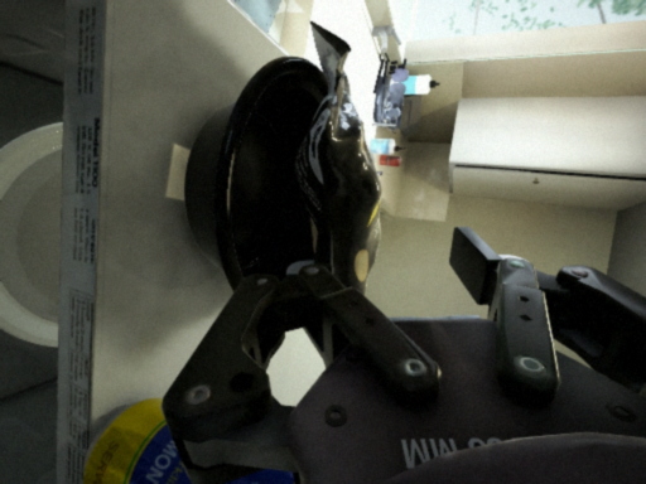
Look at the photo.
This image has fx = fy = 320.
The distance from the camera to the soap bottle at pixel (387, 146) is one hundred fifty centimetres.
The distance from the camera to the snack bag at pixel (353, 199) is sixteen centimetres.
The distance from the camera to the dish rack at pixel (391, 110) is one hundred forty-seven centimetres.
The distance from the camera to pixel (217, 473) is eight centimetres.
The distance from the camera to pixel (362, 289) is twenty-two centimetres.
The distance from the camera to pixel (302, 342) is forty-one centimetres.
